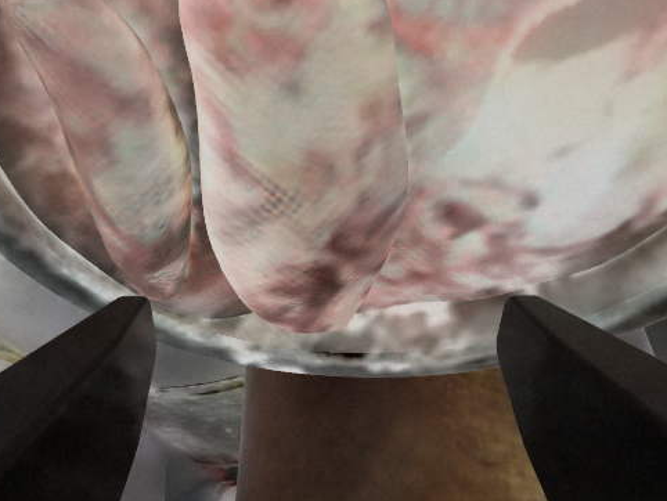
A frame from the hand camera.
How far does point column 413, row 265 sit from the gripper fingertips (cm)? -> 6.8
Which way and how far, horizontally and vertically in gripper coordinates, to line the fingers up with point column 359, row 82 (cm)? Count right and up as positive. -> 0.6, 2.4
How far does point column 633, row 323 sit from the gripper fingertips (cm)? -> 9.8
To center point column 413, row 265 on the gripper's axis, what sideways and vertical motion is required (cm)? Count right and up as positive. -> 2.5, -3.3
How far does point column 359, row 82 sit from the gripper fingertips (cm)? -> 3.8
